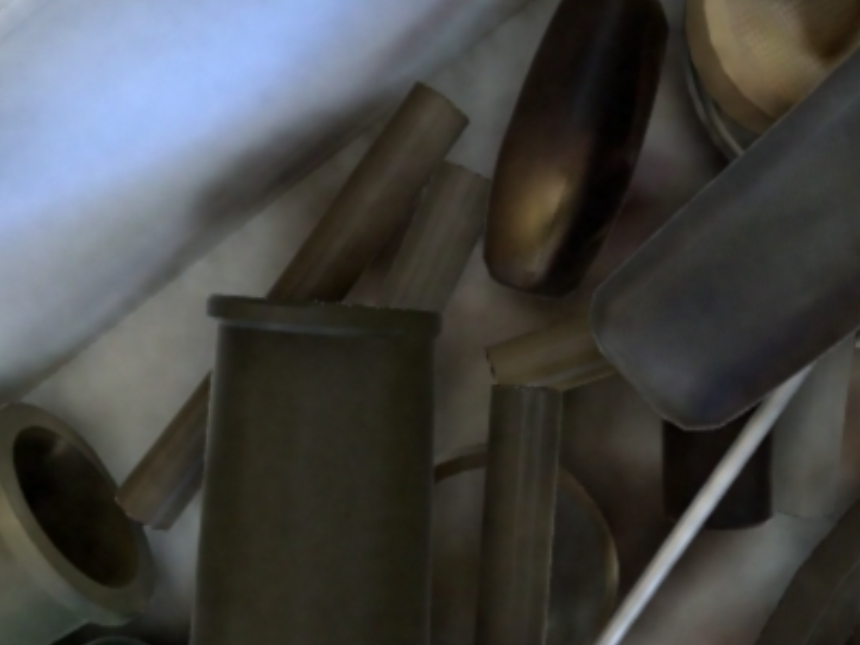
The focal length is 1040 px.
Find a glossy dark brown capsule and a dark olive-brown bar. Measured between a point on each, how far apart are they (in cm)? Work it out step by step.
Glossy dark brown capsule: at (600, 72), depth ≈ 20.8 cm
Dark olive-brown bar: at (509, 435), depth ≈ 20.8 cm
Difference in the image plane ≈ 7.5 cm
Depth difference = 20.8 − 20.8 = 0.0 cm
Distance = √(difference in the image plane² + depth difference²) = √(7.5² + 0.0²) = 7.5 cm
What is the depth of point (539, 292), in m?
0.219
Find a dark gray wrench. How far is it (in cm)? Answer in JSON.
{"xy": [739, 335], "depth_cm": 18.8}
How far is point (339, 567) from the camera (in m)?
0.184
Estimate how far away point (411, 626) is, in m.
0.194
